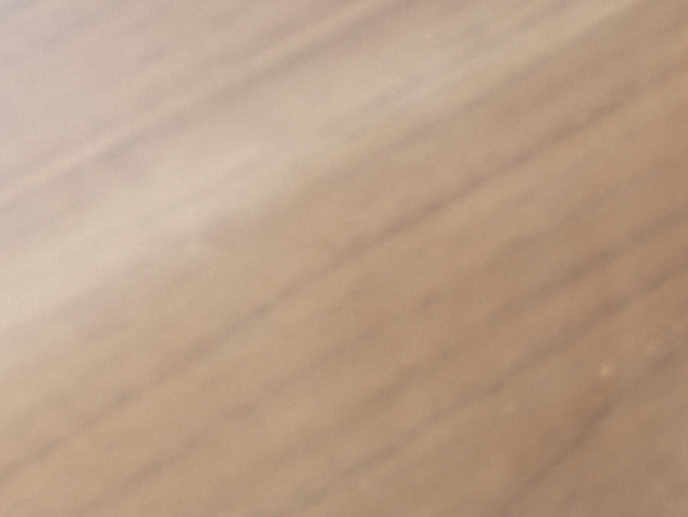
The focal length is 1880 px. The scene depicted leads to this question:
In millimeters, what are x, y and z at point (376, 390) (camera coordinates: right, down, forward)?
(4, 17, 249)

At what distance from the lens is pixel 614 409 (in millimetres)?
258

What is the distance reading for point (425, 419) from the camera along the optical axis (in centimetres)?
25.3

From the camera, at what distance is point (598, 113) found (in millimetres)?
235

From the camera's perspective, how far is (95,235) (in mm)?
230

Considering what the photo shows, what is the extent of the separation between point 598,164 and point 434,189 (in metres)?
0.021

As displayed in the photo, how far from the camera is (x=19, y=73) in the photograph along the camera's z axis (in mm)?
218

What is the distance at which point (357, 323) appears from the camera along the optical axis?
24.4cm

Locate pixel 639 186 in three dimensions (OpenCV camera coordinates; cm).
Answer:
(3.8, -0.9, 24.1)

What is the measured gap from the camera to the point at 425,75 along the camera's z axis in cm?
22.8

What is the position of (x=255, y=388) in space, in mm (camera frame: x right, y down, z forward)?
(-12, 17, 246)

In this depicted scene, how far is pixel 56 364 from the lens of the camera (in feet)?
0.782

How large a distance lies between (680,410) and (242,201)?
72 millimetres

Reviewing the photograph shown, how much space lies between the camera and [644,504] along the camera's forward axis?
0.268 metres

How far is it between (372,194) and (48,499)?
2.35 inches
